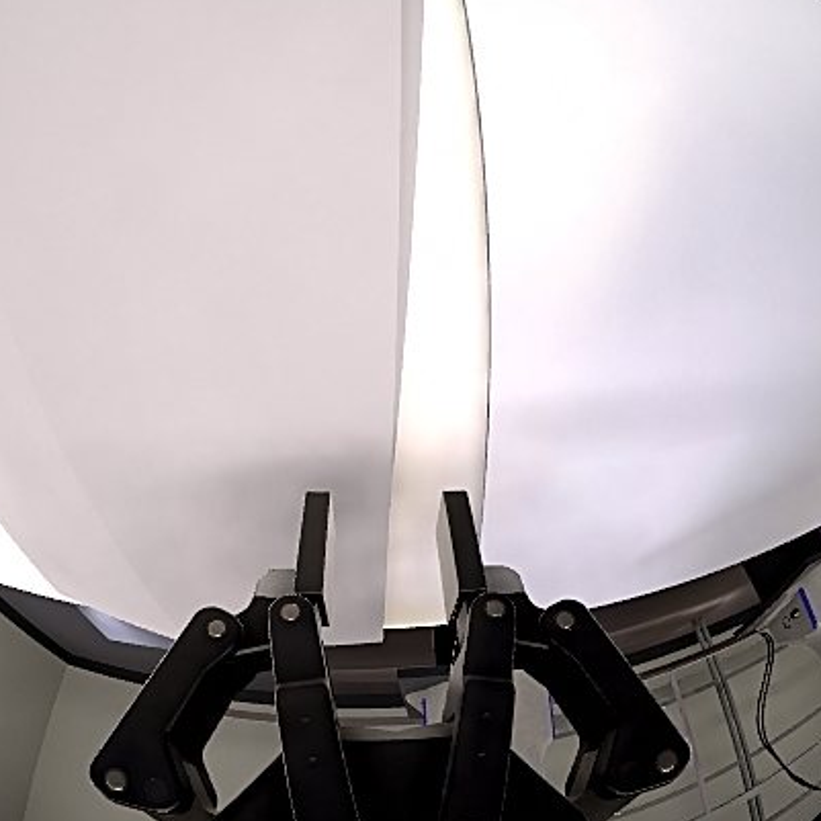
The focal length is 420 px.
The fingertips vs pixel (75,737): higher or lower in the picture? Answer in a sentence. The fingertips are higher in the picture.
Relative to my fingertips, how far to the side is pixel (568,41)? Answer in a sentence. That's 5.9 centimetres to the right.
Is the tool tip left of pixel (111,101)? no
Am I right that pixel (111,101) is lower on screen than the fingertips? No.
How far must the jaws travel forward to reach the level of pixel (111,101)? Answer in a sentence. That'd be 3.9 centimetres.
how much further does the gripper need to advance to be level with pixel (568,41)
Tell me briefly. 4.8 centimetres in the pointing direction.
